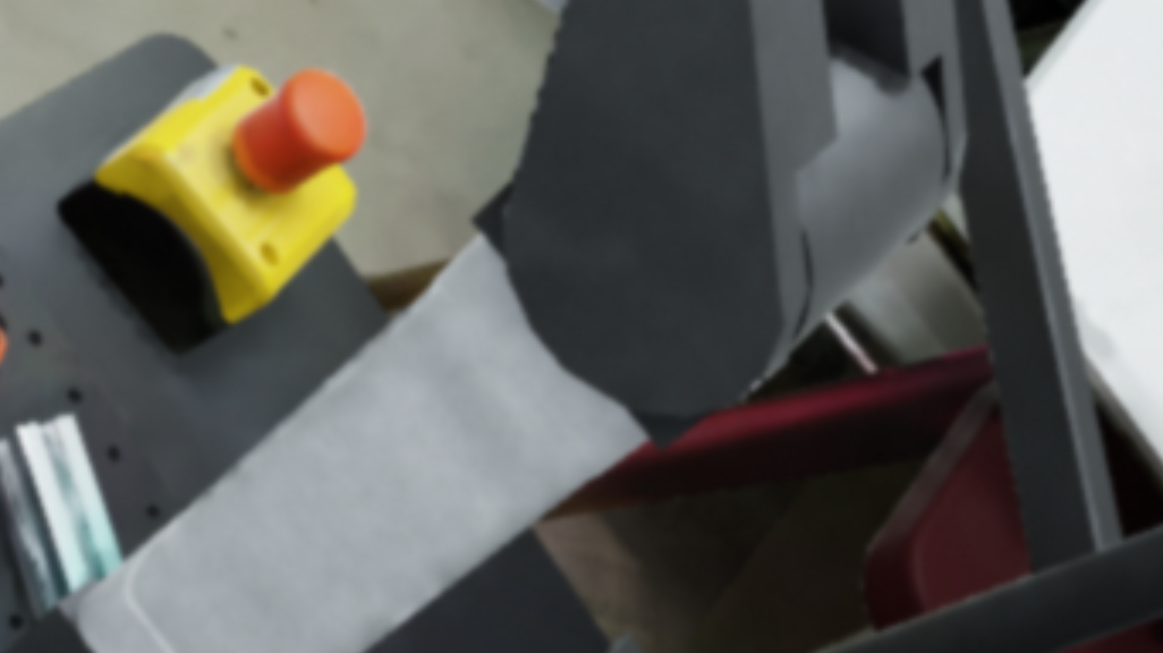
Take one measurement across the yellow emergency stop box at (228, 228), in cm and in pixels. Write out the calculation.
True size ≈ 8.5 cm
Opposite edges: (139, 125), (280, 288)
Apparent size = √((280 - 139)² + (288 - 125)²) = 216 px
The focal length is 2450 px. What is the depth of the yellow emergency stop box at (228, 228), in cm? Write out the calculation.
Depth = focal length × true size / apparent size = 2450 × 8.5 / 216 = 96.4 cm
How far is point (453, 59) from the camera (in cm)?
245.3
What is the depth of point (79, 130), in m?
0.96
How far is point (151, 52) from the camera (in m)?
1.01
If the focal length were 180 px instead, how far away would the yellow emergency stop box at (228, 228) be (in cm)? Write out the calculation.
Depth = focal length × true size / apparent size = 180 × 8.5 / 216 = 7.1 cm
